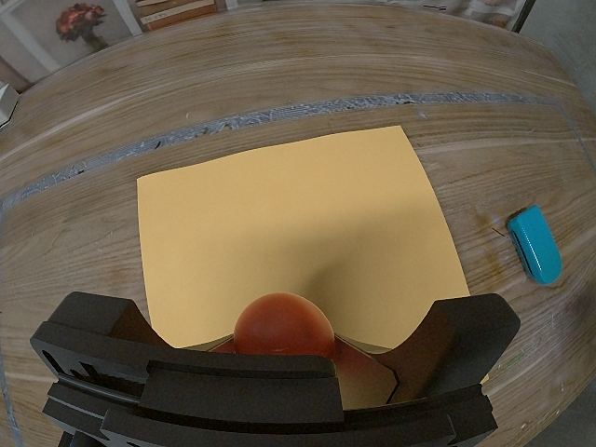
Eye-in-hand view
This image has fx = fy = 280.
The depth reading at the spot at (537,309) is 23 centimeters.
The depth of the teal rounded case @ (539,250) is 23 centimeters.
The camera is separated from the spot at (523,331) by 23 centimeters.
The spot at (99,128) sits 29 centimeters from the camera.
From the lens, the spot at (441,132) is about 30 centimeters away.
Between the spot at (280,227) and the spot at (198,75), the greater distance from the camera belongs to the spot at (198,75).
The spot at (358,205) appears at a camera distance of 26 centimeters.
